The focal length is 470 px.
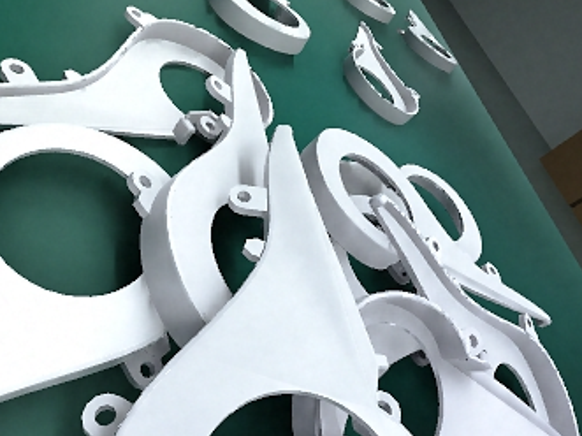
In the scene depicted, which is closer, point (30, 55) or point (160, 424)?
point (160, 424)

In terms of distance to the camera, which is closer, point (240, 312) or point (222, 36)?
point (240, 312)

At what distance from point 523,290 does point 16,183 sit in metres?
0.199

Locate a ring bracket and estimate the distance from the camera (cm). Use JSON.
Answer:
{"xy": [122, 78], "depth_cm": 11.7}

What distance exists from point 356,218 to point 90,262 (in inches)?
2.48

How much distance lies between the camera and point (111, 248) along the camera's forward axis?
9.1 cm

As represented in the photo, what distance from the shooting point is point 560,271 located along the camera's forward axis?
0.255m

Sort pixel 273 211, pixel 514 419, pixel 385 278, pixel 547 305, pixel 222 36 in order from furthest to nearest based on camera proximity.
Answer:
pixel 547 305 > pixel 222 36 > pixel 385 278 > pixel 514 419 > pixel 273 211

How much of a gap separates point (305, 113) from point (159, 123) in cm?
7.4

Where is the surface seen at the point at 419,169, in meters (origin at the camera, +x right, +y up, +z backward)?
(0.049, 0.019, -0.184)

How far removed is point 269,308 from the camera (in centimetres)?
7.5

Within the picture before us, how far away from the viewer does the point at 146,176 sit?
89 millimetres

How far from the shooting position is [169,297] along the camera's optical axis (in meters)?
0.077

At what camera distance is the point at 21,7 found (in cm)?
11.4

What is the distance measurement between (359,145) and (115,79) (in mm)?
72

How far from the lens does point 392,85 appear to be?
25.6 centimetres

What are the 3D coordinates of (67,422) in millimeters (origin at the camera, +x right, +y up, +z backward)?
(-34, -31, -69)

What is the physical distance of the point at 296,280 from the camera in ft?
0.263
